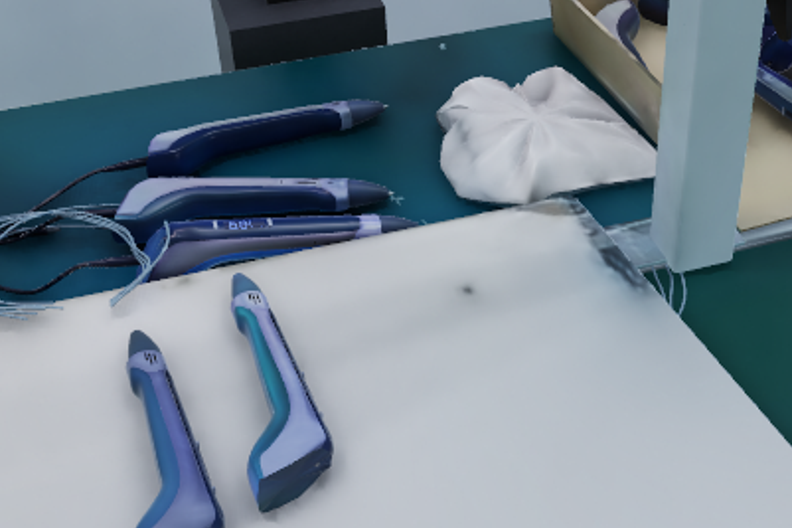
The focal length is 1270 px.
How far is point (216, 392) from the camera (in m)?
0.717
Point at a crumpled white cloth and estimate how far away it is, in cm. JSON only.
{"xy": [496, 159], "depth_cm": 88.7}
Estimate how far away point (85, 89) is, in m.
2.418
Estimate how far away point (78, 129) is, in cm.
97.3
